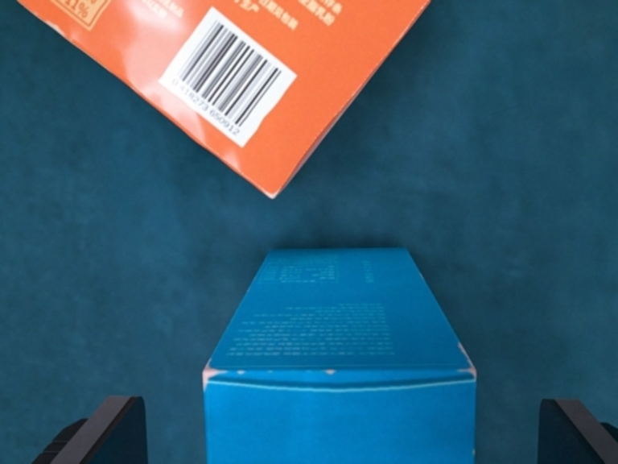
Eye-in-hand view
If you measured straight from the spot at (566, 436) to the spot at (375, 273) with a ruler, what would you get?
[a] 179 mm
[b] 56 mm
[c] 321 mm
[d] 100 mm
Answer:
d
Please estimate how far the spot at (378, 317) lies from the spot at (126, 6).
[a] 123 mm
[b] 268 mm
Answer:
a
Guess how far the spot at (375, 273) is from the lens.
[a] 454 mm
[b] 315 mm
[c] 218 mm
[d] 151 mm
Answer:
c
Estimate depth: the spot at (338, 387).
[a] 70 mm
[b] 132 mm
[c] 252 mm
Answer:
b
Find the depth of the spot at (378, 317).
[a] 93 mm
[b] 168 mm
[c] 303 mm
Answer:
b
